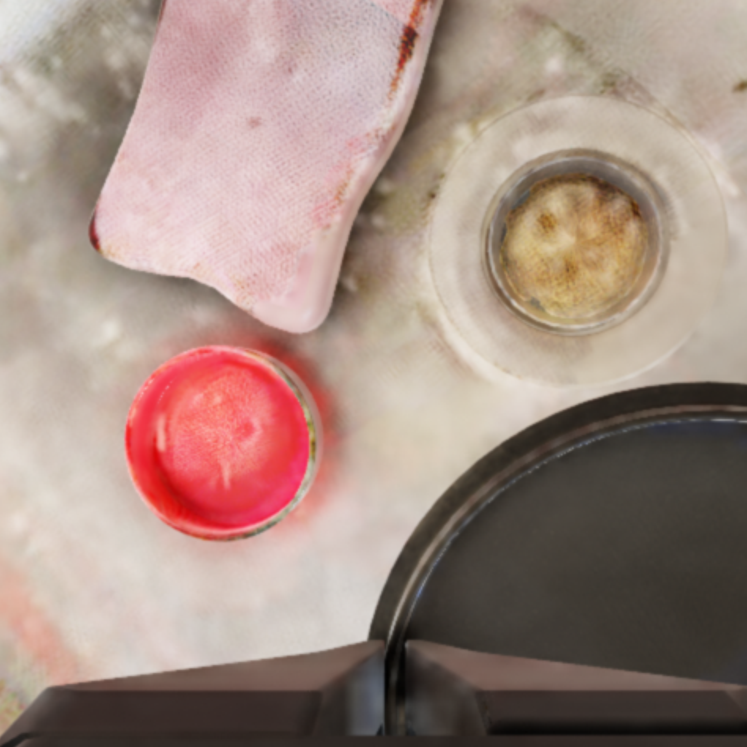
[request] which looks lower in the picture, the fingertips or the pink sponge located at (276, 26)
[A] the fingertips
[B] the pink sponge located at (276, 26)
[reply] [A] the fingertips
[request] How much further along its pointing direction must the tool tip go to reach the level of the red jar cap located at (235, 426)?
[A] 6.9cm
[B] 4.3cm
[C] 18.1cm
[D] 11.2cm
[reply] [D] 11.2cm
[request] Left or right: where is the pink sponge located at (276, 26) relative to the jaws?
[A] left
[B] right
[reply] [A] left
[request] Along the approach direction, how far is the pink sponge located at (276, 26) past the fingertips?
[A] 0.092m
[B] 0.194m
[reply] [A] 0.092m
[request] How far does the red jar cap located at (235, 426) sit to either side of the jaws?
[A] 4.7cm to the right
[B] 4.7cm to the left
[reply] [B] 4.7cm to the left
